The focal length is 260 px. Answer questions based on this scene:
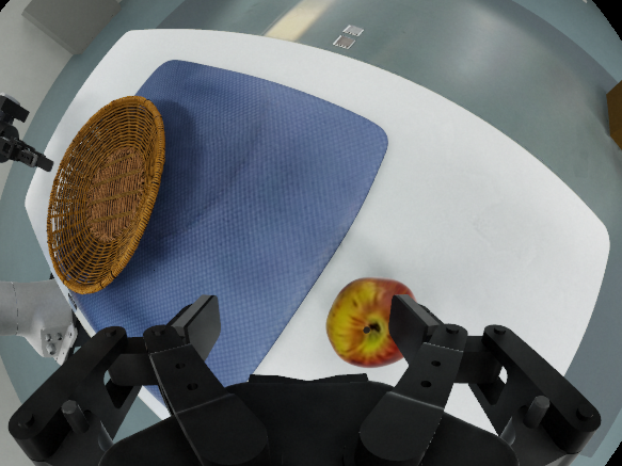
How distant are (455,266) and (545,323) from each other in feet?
0.488

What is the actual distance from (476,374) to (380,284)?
11.1 centimetres

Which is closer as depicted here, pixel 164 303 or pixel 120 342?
pixel 120 342

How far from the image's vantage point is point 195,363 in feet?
0.173

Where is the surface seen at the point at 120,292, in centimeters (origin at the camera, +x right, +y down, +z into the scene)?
(-25.6, 7.9, 27.8)

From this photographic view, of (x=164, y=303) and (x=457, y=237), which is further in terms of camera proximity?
(x=164, y=303)

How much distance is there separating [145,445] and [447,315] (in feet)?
0.852

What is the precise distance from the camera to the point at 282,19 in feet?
4.286

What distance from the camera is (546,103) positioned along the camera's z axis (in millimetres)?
964

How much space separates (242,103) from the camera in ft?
0.959

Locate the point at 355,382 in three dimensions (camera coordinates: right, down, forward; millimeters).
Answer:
(12, 37, 57)

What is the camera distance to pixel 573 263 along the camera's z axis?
204 millimetres

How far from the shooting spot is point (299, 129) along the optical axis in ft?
0.897

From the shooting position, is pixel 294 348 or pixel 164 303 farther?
pixel 164 303

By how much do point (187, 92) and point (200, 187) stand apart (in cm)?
16.6

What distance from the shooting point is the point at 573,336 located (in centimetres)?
18.8

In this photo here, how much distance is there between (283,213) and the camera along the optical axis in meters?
0.260
